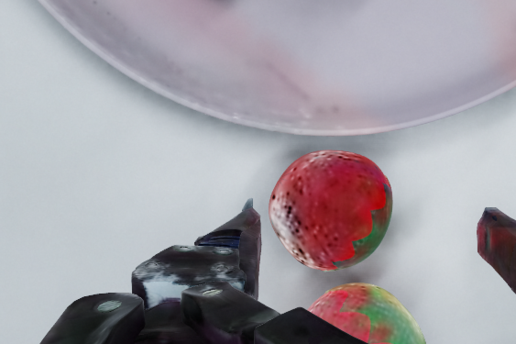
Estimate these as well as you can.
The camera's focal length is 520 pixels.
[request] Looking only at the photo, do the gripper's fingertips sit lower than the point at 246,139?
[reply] yes
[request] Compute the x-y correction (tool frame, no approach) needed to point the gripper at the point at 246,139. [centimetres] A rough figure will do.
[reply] 5 cm to the left, then 3 cm up
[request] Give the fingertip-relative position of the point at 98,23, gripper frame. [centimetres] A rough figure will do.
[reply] 10 cm to the left, then 7 cm up, then 1 cm forward
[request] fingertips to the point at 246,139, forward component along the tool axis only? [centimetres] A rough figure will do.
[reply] 2 cm
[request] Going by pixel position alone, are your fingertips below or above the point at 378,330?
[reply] above
